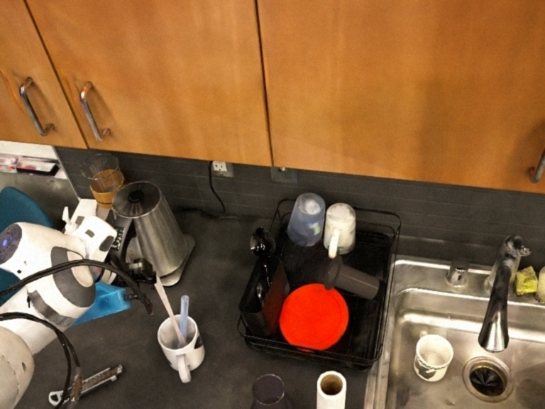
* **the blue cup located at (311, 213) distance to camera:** 1.31 m
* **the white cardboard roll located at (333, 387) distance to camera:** 1.05 m
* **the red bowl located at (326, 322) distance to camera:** 1.23 m
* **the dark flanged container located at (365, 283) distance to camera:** 1.24 m
